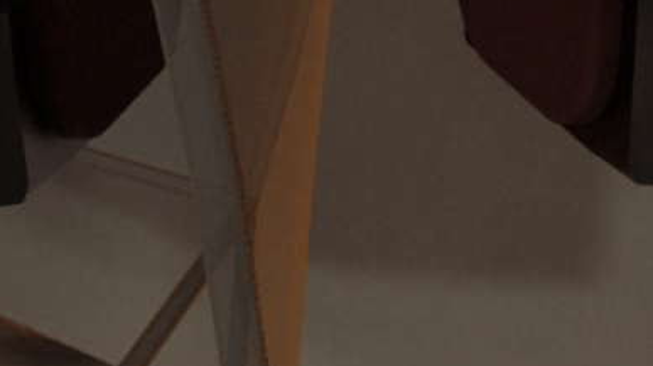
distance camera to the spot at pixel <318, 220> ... 29 centimeters
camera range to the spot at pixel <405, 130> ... 28 centimeters
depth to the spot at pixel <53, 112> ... 12 centimeters
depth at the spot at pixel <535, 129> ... 26 centimeters
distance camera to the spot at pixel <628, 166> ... 11 centimeters
